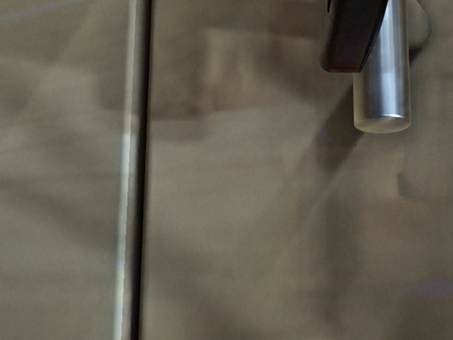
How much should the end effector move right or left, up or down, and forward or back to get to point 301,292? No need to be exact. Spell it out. One inch to the left, one inch down, three inches forward.
